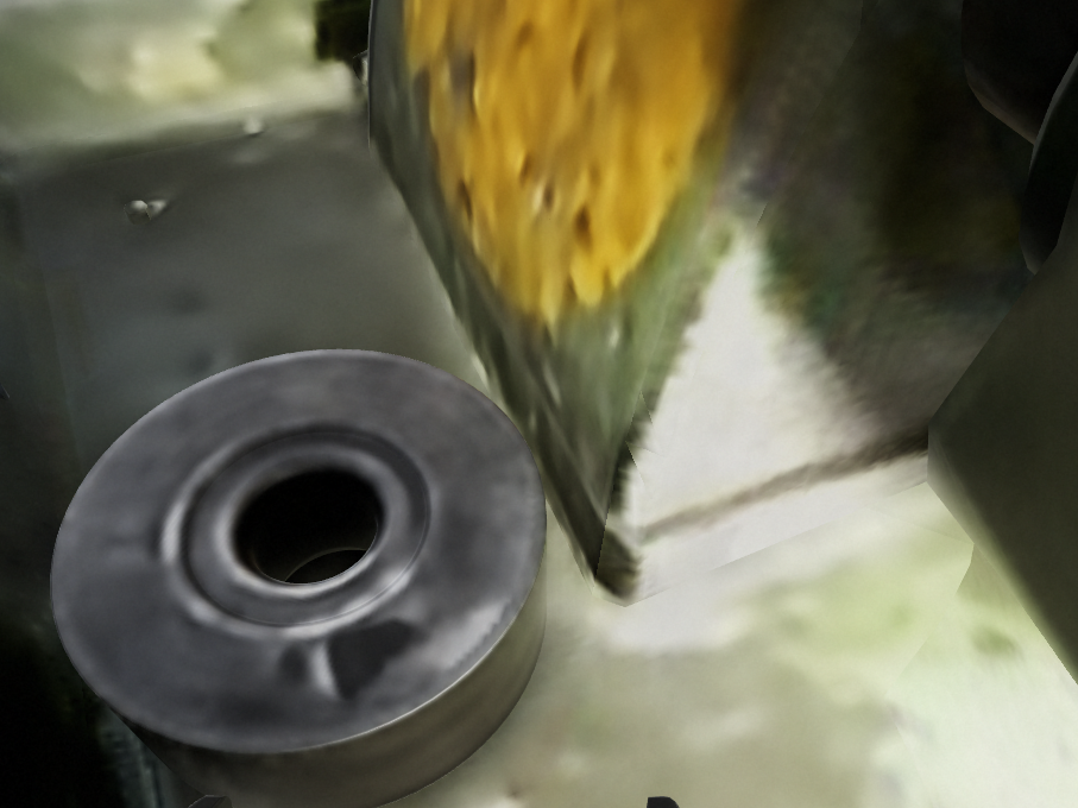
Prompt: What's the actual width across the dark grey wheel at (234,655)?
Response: 4in.

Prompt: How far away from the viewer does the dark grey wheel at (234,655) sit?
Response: 7in.

